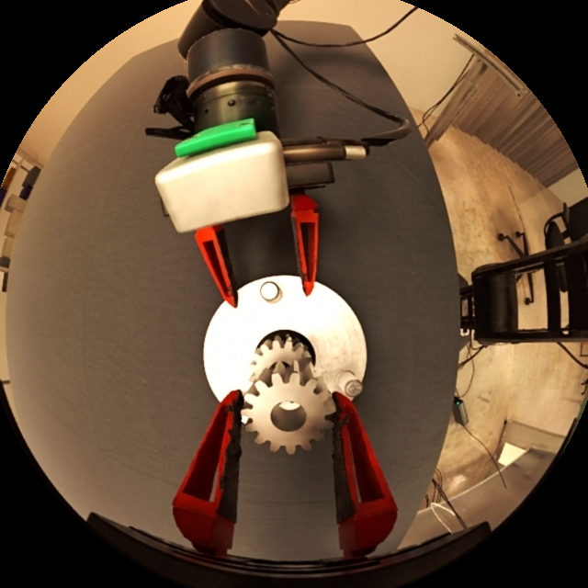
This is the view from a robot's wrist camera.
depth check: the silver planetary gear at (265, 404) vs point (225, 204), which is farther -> the silver planetary gear at (265, 404)
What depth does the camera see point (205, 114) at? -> 9 centimetres
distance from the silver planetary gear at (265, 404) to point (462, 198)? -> 190 centimetres
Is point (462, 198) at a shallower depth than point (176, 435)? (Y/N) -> N
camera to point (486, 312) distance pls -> 34 centimetres
